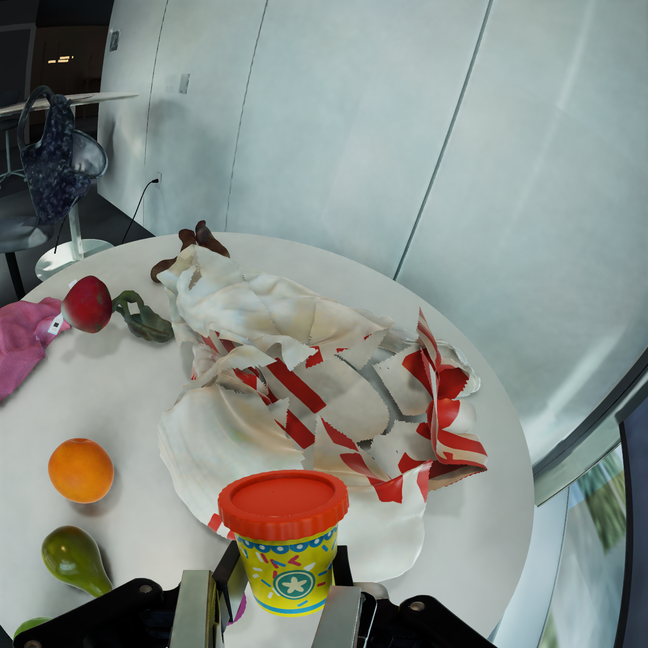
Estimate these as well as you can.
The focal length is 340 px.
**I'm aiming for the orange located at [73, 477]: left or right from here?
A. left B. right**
A. left

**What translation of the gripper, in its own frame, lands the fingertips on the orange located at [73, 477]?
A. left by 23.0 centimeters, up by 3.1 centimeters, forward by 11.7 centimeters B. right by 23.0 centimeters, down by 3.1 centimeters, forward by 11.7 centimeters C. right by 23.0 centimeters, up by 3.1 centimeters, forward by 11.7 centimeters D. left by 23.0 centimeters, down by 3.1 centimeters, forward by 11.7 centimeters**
D. left by 23.0 centimeters, down by 3.1 centimeters, forward by 11.7 centimeters

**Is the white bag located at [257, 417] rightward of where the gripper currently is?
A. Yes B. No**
B. No

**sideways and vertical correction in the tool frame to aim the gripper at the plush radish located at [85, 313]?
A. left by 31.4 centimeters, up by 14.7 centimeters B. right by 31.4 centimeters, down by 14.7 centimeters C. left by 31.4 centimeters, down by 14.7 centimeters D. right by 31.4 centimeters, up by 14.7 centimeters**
A. left by 31.4 centimeters, up by 14.7 centimeters

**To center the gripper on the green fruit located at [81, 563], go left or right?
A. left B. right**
A. left

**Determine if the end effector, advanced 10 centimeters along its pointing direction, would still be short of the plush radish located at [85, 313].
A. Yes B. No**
A. Yes

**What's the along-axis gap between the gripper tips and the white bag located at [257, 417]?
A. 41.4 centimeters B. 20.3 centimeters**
B. 20.3 centimeters

